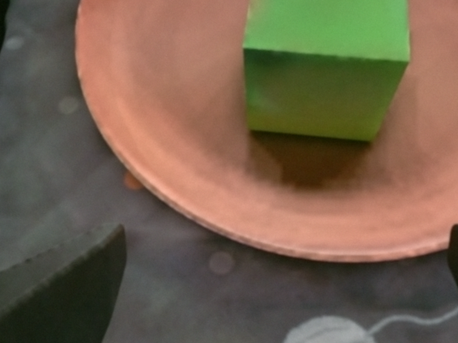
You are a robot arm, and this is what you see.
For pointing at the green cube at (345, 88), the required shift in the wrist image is up.
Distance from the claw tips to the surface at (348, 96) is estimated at 6.5 centimetres.
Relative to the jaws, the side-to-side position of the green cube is 2.3 centimetres to the right.
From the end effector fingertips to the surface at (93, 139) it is 10.5 centimetres.
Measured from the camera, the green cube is 15.0 centimetres away.
